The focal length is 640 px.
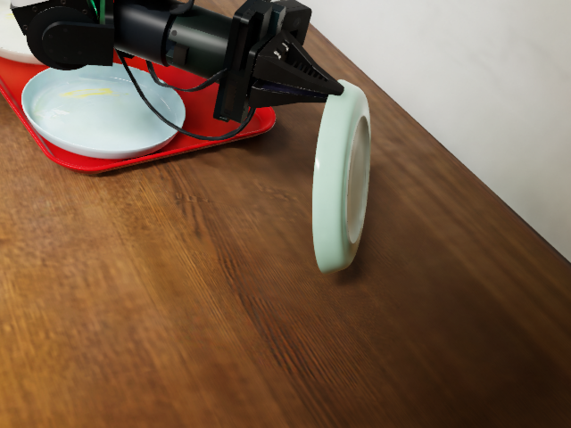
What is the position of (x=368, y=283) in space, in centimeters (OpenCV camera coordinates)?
(8.6, 7.3, 66.2)

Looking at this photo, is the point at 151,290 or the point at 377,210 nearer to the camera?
the point at 151,290

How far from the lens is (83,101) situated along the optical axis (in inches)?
30.27

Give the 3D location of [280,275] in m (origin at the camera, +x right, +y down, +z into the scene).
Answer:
(-0.005, 0.062, 0.640)

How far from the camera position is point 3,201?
0.625 m

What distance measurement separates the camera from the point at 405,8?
91.8 cm

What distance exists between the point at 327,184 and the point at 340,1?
608 mm

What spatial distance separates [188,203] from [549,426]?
0.415m

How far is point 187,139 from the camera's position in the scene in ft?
2.520

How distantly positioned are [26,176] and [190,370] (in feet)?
0.927

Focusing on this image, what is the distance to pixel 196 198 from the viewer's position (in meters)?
0.697

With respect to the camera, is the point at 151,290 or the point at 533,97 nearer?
the point at 151,290

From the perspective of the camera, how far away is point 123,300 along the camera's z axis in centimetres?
57.1

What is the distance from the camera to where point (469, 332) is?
64.5 cm

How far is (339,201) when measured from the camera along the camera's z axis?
20.76 inches

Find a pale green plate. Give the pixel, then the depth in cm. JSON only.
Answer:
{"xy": [342, 212], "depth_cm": 53.7}

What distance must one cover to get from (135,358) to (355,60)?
2.187ft

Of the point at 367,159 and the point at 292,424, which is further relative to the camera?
the point at 367,159
